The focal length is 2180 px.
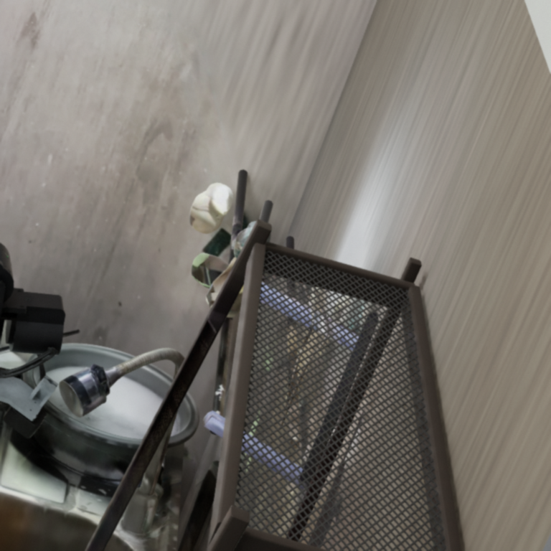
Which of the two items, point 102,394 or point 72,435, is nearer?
point 102,394

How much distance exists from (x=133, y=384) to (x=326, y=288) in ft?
3.11

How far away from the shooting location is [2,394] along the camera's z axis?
266.0cm

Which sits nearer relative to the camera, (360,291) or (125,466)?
(360,291)

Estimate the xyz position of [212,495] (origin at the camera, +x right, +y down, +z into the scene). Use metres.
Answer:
(-0.084, 0.291, 2.886)

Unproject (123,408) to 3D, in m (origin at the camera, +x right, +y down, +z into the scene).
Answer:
(-0.199, 0.174, 2.848)

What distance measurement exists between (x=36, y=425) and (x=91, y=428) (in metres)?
0.09

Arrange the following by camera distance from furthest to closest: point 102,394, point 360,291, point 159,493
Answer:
point 159,493 > point 102,394 > point 360,291

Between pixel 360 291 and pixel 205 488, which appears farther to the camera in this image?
pixel 205 488

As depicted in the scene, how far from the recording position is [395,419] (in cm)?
182.9

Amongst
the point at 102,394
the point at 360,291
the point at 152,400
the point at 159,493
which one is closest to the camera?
the point at 360,291

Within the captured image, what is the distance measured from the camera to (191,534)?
2909 mm

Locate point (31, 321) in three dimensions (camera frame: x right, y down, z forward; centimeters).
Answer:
(-29.5, 5.6, 263.7)

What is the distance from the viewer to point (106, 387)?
97.88 inches

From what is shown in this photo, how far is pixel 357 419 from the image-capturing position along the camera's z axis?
1806 mm

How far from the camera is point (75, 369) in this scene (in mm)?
2900

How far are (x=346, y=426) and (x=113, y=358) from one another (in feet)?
3.85

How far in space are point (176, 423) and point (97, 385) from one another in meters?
0.40

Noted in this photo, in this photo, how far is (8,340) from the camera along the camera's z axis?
2.65 m

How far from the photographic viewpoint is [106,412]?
2825mm

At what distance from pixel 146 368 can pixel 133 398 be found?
6.1 centimetres

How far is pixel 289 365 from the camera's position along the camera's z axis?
2500 millimetres

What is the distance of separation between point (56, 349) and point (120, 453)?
0.19 m
